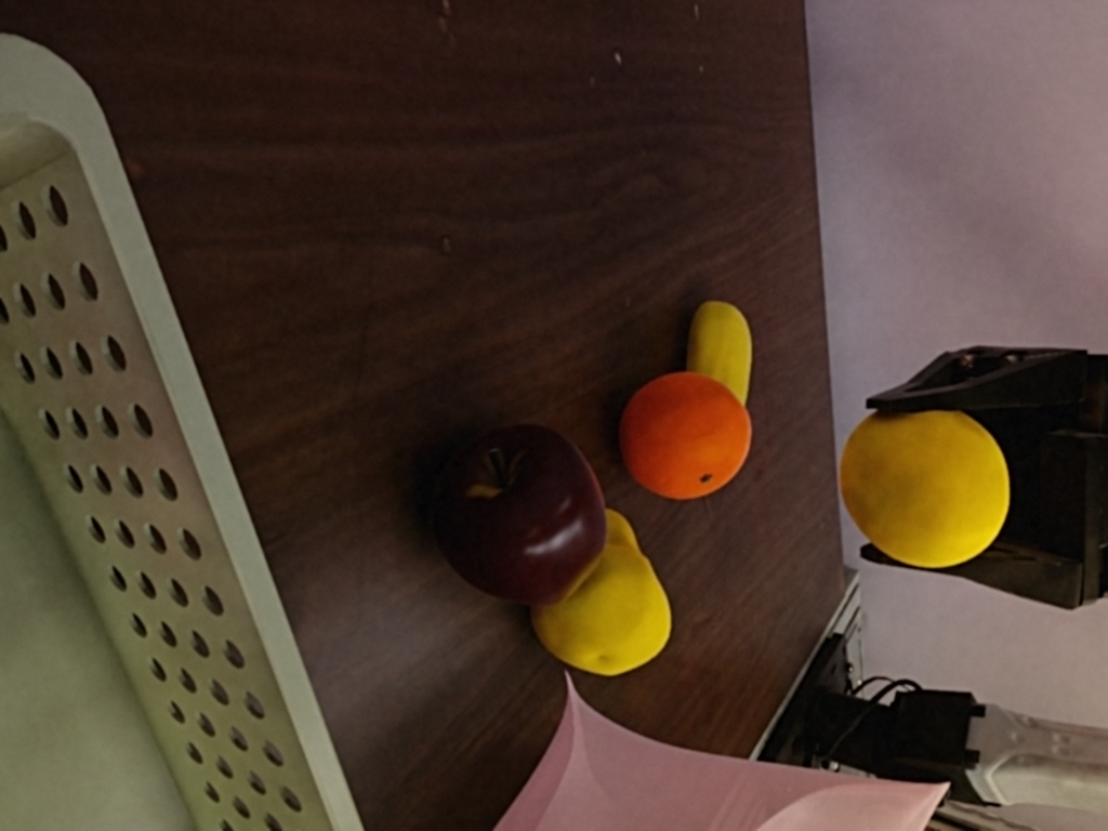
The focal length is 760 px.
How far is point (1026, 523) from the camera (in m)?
0.335
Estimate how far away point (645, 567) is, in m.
0.360
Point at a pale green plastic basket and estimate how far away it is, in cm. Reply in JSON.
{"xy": [65, 643], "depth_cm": 21.3}
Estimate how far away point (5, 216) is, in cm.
16.0
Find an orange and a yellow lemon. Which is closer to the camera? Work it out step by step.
Orange: at (693, 412), depth: about 39.8 cm
Yellow lemon: at (910, 480), depth: about 28.4 cm
Comparison: 28.4 < 39.8
Closer to the camera: yellow lemon
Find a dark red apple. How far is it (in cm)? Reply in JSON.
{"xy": [501, 539], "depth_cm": 28.3}
